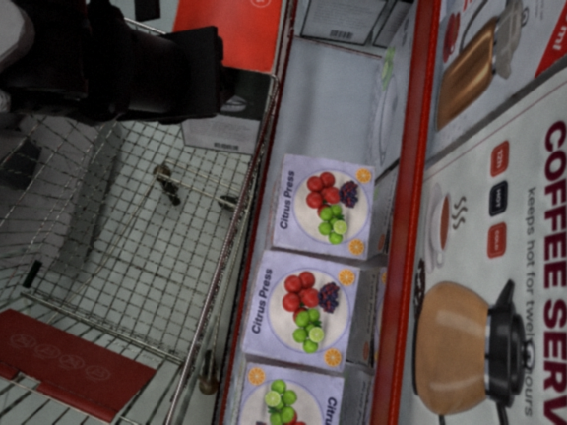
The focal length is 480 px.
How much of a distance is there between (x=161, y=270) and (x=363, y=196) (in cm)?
99.5

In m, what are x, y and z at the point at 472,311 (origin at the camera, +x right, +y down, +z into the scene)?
(0.104, 0.055, 0.268)

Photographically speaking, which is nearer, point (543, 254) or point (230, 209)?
point (543, 254)

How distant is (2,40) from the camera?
0.233 m

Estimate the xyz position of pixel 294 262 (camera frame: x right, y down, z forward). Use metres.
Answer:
(0.012, 0.055, 0.531)

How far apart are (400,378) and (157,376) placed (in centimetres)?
116.5

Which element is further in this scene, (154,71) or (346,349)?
(346,349)

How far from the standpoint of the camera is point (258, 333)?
0.511m

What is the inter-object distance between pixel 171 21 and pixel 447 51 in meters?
1.394

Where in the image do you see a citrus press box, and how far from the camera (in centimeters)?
(281, 312), 51.7 centimeters

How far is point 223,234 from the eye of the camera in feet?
4.793

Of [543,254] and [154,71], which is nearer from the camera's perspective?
[543,254]

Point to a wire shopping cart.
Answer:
(88, 383)

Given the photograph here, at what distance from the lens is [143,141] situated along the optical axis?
1495 mm

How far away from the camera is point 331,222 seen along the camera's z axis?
0.544 m

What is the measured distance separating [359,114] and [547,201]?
557 millimetres

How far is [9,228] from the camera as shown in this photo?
1164 mm

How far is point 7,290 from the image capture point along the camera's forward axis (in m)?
1.361

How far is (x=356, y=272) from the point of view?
1.755 ft
